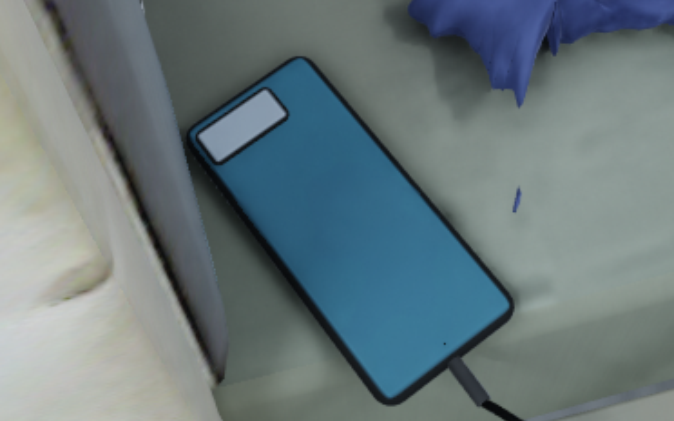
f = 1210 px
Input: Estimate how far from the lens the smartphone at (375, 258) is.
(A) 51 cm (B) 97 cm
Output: A
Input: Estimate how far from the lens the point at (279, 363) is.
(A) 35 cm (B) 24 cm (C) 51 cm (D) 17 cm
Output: C
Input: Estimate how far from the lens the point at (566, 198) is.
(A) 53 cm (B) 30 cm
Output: A
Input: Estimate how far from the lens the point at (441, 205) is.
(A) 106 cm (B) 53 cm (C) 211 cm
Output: B
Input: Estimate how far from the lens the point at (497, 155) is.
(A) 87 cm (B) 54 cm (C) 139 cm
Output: B
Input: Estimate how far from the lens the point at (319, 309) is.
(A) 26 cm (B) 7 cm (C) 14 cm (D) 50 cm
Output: D
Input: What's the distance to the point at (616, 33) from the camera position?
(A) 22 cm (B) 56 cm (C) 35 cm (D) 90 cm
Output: B
